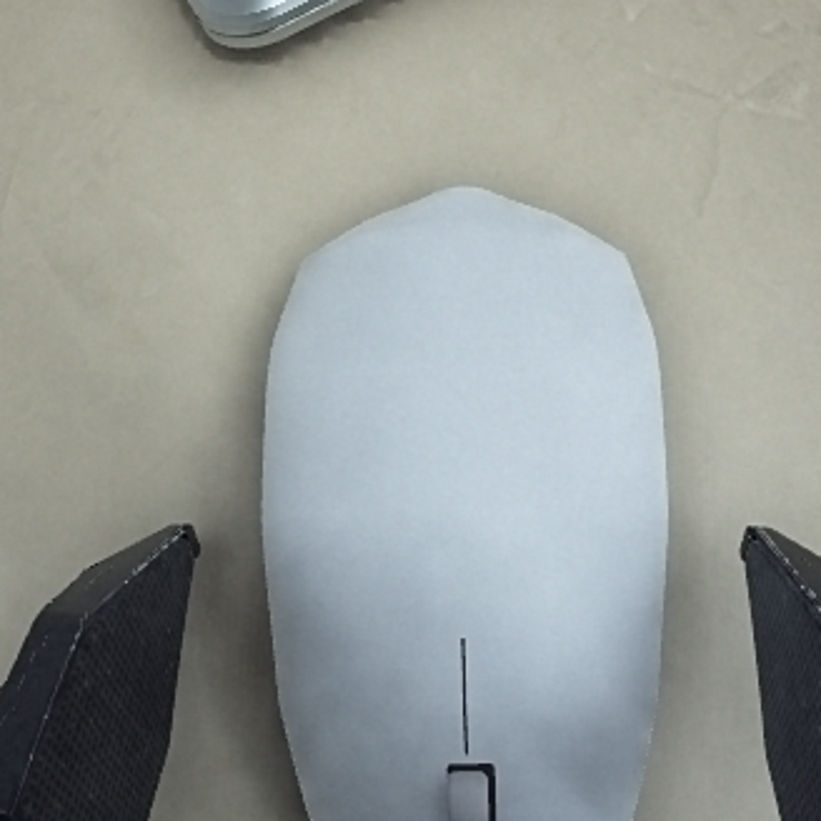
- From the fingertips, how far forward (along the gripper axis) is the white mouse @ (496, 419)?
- 8mm
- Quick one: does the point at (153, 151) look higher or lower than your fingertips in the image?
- higher
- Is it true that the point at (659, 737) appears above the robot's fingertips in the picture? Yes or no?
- no
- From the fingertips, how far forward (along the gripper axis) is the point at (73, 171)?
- 69mm
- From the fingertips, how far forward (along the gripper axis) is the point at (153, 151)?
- 71mm
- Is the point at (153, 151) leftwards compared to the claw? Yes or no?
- yes
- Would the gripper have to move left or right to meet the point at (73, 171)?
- left
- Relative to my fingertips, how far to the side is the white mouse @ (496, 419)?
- right 5mm
